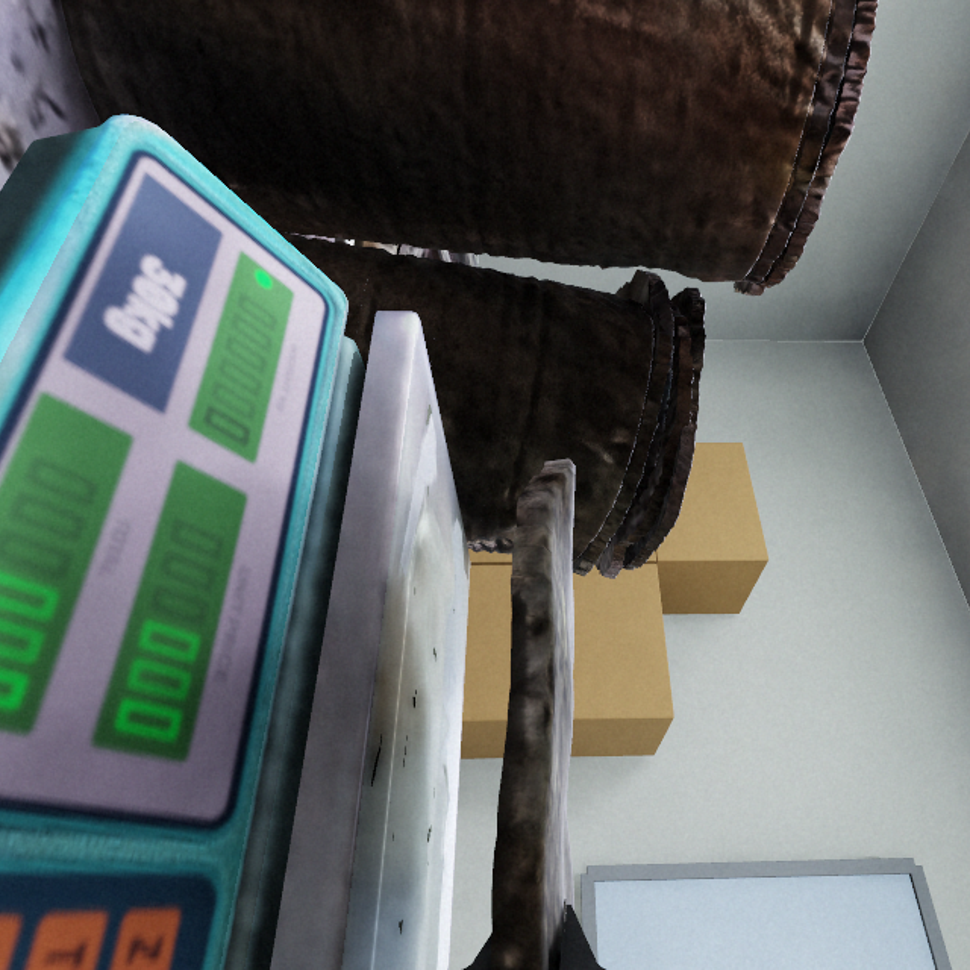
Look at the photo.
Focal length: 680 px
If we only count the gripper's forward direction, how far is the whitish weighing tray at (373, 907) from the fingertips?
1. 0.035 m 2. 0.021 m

1

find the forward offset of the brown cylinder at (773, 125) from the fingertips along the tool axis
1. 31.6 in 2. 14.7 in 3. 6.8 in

3

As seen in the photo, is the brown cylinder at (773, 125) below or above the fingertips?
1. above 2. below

1

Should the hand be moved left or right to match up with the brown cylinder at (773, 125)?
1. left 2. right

2

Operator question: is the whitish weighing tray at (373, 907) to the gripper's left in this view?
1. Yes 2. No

1

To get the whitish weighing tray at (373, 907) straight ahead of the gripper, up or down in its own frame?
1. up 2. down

2

